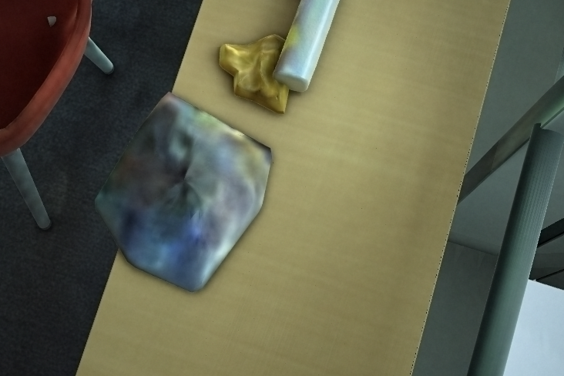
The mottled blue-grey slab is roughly 0.7 feet across.
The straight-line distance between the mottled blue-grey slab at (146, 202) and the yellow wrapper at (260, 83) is 0.8 feet.
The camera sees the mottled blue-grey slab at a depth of 4.5 feet.
